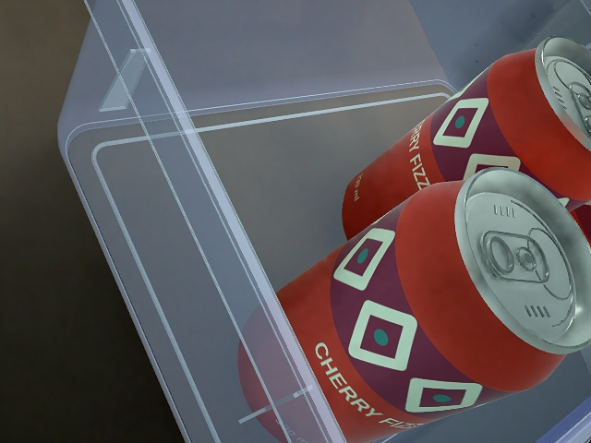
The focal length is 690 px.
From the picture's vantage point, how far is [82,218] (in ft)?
0.850

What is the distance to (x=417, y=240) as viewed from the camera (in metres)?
0.186

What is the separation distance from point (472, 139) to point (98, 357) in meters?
0.155

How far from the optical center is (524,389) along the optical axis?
0.622ft

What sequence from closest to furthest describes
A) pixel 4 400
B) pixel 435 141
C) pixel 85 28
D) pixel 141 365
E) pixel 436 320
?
1. pixel 436 320
2. pixel 4 400
3. pixel 141 365
4. pixel 435 141
5. pixel 85 28

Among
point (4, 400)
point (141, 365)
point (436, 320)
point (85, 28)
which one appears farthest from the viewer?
point (85, 28)

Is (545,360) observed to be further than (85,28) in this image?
No

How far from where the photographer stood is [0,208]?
0.244 metres

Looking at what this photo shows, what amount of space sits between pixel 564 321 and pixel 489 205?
0.123 feet

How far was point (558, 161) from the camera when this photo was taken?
243mm

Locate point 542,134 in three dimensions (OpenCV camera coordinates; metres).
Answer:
(0.086, -0.030, 0.241)

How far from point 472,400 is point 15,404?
14.0cm

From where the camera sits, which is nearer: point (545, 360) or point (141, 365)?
point (545, 360)

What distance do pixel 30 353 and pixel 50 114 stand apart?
9.7 cm

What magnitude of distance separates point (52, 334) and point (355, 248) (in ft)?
0.352

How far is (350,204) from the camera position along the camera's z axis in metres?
0.315

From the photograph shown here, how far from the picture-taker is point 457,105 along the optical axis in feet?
0.882

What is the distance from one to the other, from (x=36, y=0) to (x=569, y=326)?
0.244m

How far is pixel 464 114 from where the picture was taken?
26.3 cm

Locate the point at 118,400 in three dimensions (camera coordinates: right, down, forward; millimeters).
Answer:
(-60, 61, 236)

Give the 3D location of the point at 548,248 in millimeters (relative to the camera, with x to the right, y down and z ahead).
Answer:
(74, 8, 201)

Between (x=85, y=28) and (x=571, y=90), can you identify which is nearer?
(x=571, y=90)

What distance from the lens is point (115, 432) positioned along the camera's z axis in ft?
0.757
